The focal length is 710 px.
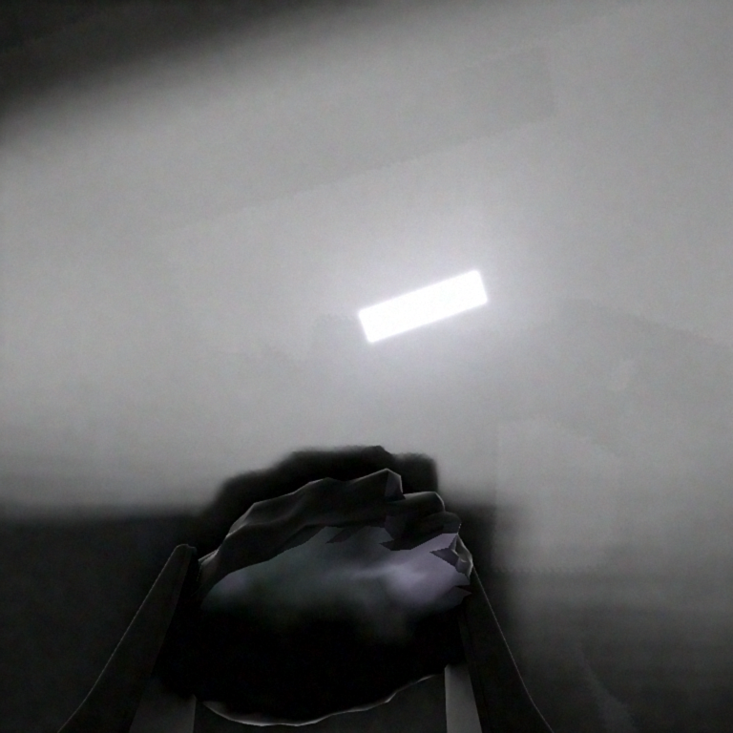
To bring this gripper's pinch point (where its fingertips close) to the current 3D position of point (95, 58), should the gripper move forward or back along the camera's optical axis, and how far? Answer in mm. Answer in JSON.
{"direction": "back", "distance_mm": 21}

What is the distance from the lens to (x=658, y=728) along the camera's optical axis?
0.13 metres

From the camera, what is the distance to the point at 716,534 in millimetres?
119

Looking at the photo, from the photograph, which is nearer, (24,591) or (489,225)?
(489,225)

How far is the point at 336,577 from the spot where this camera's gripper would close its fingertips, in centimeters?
1.7

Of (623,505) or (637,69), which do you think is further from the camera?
(623,505)

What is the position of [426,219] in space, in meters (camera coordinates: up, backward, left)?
(0.021, -0.101, -0.009)

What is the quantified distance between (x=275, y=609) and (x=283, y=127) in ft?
0.22

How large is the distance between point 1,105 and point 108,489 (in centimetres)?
5.9

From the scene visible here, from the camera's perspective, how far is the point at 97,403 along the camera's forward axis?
0.11 m

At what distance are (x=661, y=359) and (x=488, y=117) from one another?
4.5cm

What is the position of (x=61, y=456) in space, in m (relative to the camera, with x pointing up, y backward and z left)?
(-0.014, -0.113, 0.049)

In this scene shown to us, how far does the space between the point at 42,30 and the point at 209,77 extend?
0.072 ft

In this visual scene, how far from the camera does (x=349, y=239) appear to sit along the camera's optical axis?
102 millimetres

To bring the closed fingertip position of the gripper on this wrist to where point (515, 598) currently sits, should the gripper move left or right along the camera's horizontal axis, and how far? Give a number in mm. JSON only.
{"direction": "right", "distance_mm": 32}

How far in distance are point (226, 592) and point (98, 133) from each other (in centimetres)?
6.6

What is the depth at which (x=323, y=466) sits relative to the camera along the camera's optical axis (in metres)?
0.11

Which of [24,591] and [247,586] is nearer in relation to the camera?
[247,586]

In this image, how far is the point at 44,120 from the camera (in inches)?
3.78

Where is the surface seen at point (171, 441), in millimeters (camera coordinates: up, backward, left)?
(-12, -112, 31)

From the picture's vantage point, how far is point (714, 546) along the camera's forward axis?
0.392 ft

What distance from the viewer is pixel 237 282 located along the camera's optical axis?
0.340ft

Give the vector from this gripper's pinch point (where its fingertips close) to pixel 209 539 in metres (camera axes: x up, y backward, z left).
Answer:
(0.004, -0.005, 0.020)

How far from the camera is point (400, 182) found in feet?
0.33
